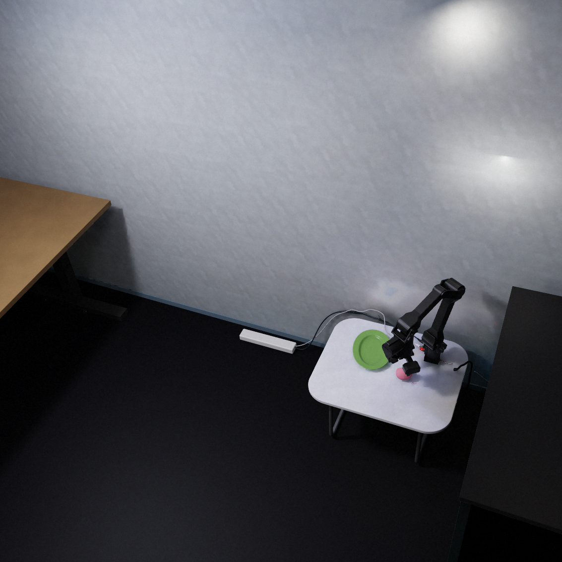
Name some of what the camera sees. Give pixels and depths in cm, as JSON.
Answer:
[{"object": "green plate", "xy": [376, 358], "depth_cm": 287.0}]

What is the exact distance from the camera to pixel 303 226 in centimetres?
290.1

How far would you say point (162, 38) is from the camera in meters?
2.56

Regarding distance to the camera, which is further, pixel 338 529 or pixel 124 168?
pixel 124 168

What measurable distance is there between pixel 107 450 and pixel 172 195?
3.977 feet

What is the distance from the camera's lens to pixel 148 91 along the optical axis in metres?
2.76

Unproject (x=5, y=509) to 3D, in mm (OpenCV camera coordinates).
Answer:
(-1181, 981, 2827)

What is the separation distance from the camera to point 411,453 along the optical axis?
2899 millimetres

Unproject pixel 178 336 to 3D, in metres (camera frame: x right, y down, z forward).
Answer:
(-0.541, 0.292, 3.513)

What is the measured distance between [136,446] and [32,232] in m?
1.09

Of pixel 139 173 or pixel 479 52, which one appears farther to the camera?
pixel 139 173

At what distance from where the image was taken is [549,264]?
2515 mm

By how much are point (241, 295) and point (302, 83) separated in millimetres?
1273

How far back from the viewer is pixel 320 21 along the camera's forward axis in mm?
2256

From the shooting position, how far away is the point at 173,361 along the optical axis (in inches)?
133.26

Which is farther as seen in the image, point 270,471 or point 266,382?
point 266,382

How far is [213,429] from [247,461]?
0.24m

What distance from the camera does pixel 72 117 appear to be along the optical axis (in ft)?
9.99
